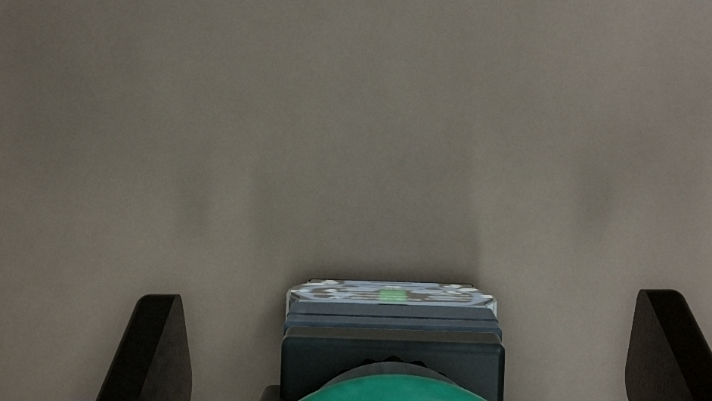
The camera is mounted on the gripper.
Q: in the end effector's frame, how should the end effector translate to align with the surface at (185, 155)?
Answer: 4.4 centimetres left, 1.3 centimetres up
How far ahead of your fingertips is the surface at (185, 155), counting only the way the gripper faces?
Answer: 3.1 centimetres
